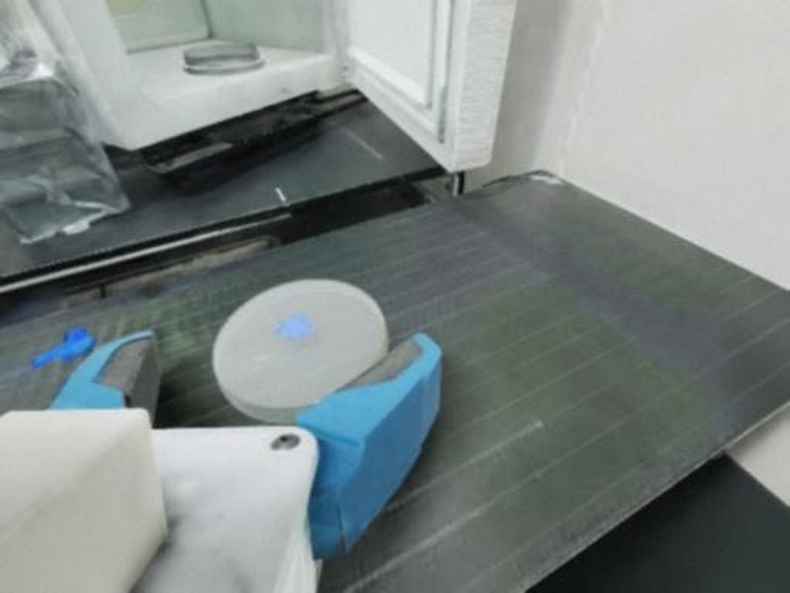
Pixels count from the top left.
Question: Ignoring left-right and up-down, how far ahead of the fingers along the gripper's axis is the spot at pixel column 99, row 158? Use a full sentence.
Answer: The axial distance from the jaws to the spot at pixel column 99, row 158 is 14.4cm.

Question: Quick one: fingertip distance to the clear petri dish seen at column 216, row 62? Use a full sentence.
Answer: From the end effector fingertips to the clear petri dish seen at column 216, row 62 it is 37.4cm.

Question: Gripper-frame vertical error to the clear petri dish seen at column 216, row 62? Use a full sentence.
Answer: The up/down offset of the clear petri dish seen at column 216, row 62 from the tool axis, in the end effector's frame, is 19.0cm up.

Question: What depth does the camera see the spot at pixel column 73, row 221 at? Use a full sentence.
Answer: In camera coordinates, the spot at pixel column 73, row 221 has a depth of 32.5cm.

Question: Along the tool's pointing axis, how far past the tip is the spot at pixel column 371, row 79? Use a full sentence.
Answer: The remaining forward travel before the fingers are even with the spot at pixel column 371, row 79 is 31.1cm.

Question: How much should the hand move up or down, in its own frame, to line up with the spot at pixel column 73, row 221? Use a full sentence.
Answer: The gripper's vertical error to the spot at pixel column 73, row 221, expressed in its own frame, is 4.2cm up.

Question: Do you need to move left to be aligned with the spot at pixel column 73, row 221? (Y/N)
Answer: Y

